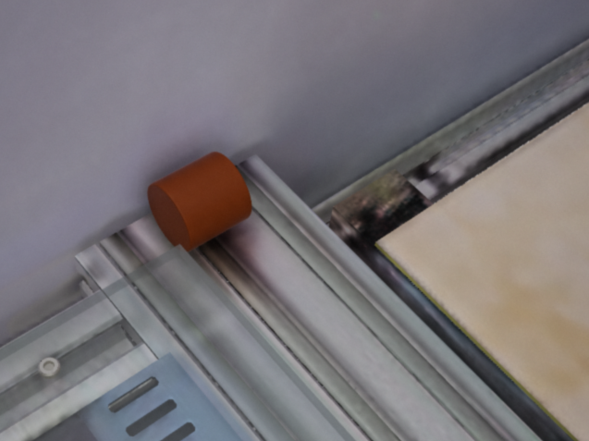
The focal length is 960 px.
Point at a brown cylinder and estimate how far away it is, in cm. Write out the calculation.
Location: (207, 212)
Edges: (182, 167), (218, 234)
Span in pixels = sqrt((218 - 182)^2 + (234 - 167)^2) = 76 px
Actual span ≈ 2.9 cm
Distance = focal length * actual span / span in pixels = 960 * 2.9 / 76 = 36.6 cm
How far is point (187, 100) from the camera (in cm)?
35.6
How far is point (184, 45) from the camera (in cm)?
33.2
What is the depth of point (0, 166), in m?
0.31
